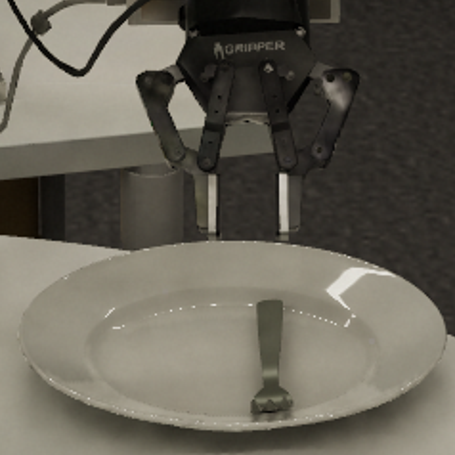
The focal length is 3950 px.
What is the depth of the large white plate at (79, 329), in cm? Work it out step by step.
Real size ≈ 25.6 cm
Edge pixels: (17, 335), (446, 335)
Size in the image = 446 - 17 = 429 px
Depth = focal length · real size / size in the image = 3950 · 25.6 / 429 = 235.7 cm
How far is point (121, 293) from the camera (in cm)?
242.1
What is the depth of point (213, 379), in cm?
233.4
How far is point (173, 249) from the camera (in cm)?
245.8
